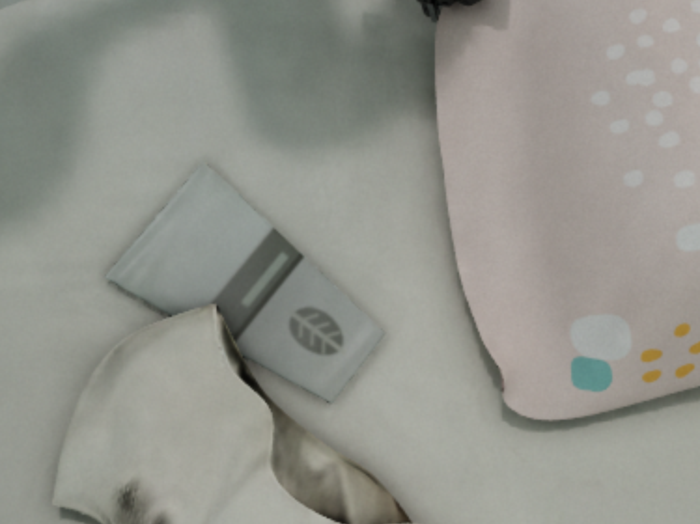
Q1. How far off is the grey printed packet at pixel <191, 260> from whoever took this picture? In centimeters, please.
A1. Maybe 98.7 centimetres.

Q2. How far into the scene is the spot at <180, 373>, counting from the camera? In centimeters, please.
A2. About 93.3 centimetres.

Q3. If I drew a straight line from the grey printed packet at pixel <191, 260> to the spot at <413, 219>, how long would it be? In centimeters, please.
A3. It comes to 18.7 centimetres.

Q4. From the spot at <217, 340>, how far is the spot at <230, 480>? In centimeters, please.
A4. About 11.0 centimetres.

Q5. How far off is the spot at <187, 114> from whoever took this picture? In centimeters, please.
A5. I'd say 102.1 centimetres.

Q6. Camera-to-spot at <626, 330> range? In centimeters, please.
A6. Looks like 94.5 centimetres.

